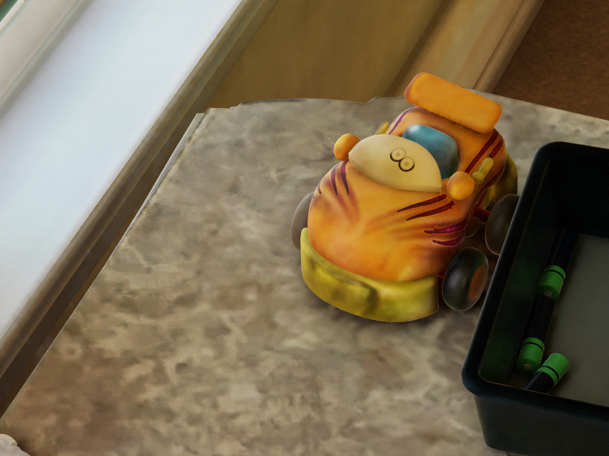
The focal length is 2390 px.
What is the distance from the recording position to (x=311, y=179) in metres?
1.22

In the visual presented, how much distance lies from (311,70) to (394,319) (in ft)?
2.05

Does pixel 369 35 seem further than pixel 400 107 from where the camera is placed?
Yes

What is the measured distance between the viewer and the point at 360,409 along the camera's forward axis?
1.09 meters

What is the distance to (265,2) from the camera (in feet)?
5.04

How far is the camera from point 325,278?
112.5 cm

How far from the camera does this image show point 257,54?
5.283 ft

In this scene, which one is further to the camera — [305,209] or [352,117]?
[352,117]

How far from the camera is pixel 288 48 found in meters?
1.67

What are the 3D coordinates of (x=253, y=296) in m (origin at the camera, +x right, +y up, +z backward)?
(-0.025, -0.033, -1.153)

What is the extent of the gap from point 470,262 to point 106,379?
179 millimetres

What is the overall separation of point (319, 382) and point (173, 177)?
0.17 meters

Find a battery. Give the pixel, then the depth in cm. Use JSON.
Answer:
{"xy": [552, 274], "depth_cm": 113.2}

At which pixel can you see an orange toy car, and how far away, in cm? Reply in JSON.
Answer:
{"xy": [402, 191], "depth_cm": 111.8}

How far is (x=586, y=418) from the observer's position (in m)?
1.02

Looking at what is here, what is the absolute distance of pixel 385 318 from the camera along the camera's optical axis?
1.12m

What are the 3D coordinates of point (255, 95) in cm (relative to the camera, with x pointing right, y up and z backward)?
(-3.3, 9.0, -162.8)

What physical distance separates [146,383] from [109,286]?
6.9cm

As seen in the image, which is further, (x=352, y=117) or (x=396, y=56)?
(x=396, y=56)
